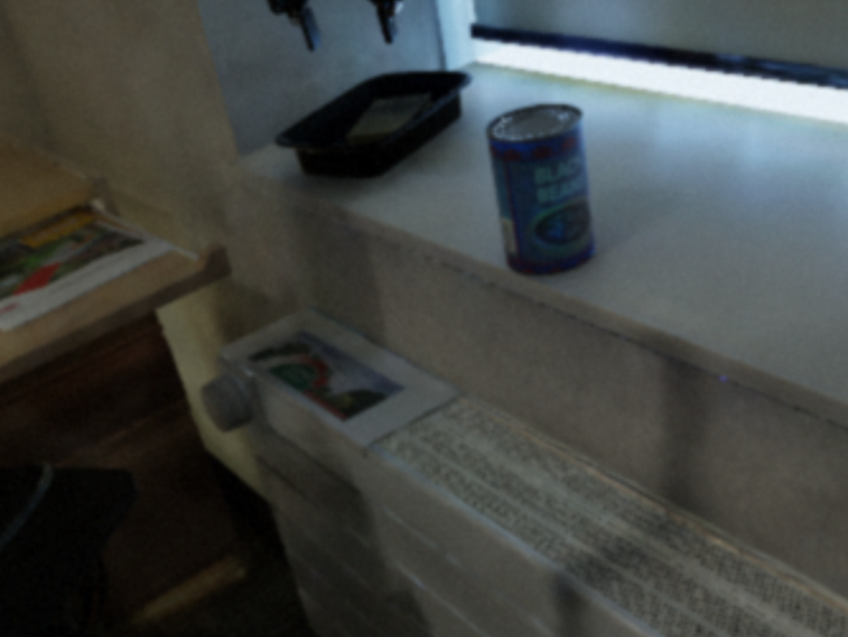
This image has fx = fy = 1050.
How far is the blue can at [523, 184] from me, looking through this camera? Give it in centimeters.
79.3 cm

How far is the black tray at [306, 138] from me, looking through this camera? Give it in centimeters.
114.6 cm

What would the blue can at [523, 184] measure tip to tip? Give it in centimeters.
13.4 cm

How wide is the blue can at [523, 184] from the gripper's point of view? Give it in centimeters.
7.0 cm

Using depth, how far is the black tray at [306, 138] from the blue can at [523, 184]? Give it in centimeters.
42.7 cm

